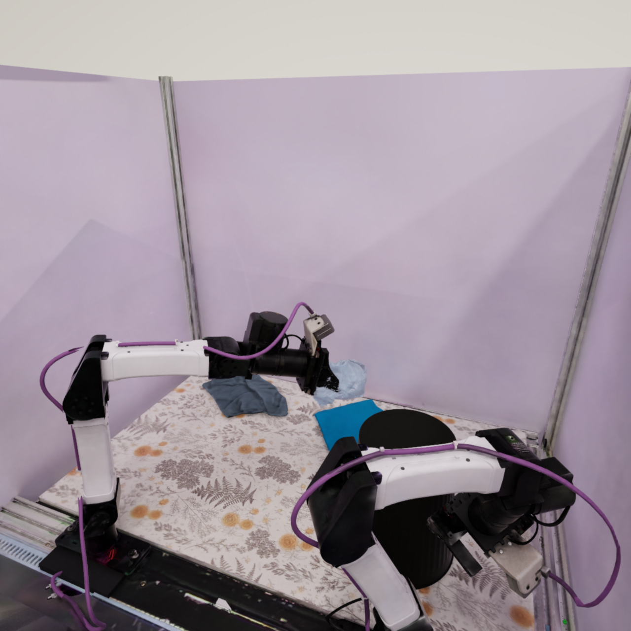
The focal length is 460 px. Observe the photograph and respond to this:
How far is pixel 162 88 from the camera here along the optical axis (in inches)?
53.05

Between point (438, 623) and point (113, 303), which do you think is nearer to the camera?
point (438, 623)

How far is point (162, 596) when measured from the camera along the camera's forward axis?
86.9 centimetres

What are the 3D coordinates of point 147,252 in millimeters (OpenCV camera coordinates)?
(-517, -194, 1403)

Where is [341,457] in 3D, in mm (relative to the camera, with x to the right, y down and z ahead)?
(33, 179, 577)

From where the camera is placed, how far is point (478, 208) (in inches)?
46.46

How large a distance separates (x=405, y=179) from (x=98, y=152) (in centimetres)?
80.6

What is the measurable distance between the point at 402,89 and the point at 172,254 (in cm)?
86.6

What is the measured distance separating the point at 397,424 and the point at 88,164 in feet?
3.23

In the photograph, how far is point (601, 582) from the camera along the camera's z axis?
0.78 metres

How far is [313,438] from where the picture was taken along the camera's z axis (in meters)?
1.30

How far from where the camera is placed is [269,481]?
3.759 ft

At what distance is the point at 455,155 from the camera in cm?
115.4

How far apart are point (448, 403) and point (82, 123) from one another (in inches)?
50.23

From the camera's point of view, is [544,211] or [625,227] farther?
[544,211]

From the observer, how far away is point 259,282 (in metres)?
1.51

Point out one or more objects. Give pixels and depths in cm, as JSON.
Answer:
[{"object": "light blue crumpled bag", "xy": [344, 370], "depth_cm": 93.2}]

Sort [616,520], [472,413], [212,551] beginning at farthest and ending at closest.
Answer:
[472,413] → [212,551] → [616,520]
